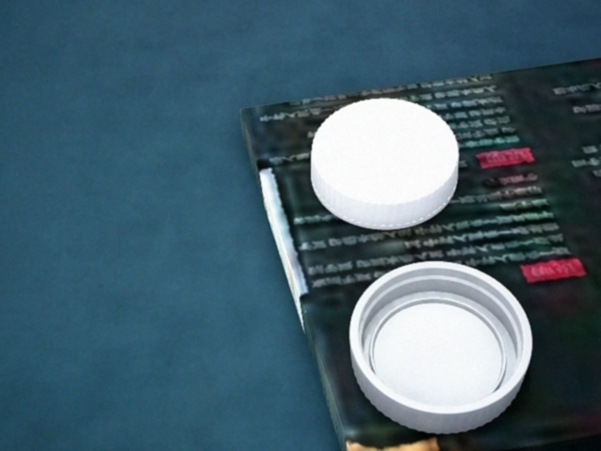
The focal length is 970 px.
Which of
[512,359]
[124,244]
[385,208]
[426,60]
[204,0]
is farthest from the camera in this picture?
[204,0]

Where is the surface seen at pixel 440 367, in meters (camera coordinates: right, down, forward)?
(0.032, 0.032, 0.218)

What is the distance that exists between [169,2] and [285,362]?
0.15 m

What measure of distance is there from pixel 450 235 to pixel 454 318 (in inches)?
1.02

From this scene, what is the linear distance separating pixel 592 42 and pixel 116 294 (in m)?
0.17

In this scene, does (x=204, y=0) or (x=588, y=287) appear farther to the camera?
(x=204, y=0)

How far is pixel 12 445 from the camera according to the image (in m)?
0.23

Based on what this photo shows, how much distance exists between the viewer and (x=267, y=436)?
0.735ft

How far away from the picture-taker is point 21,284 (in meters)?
0.26

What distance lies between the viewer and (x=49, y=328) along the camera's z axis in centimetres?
24.6

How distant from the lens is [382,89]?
0.28 meters

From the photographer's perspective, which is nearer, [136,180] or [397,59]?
[136,180]

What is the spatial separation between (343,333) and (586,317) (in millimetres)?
57

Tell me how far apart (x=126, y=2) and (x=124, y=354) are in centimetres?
14.2

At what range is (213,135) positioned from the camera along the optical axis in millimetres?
287

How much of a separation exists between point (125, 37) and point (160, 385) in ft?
0.44

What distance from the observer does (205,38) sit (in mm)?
316

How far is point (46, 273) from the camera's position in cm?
25.7

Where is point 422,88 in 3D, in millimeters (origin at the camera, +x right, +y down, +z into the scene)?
(35, -39, 279)

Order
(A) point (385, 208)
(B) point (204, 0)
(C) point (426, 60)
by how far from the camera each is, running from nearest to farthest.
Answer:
(A) point (385, 208) < (C) point (426, 60) < (B) point (204, 0)

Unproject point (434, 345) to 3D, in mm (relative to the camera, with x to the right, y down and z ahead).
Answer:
(31, 27, 222)

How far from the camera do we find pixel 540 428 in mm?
209

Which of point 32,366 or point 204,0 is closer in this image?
point 32,366
